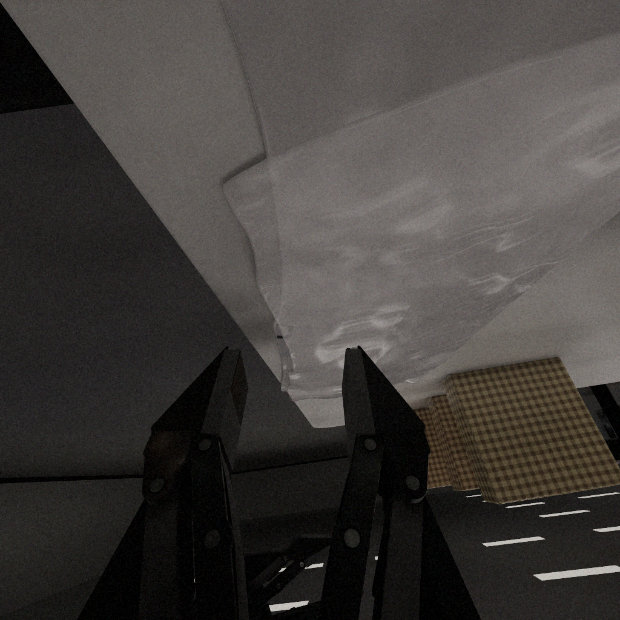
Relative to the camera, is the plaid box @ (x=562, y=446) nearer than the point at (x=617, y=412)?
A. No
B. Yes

B

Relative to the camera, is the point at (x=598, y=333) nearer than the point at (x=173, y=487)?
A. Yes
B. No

B

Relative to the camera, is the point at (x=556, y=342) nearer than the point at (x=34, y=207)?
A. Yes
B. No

A

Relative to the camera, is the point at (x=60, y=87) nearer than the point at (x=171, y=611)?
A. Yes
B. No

B

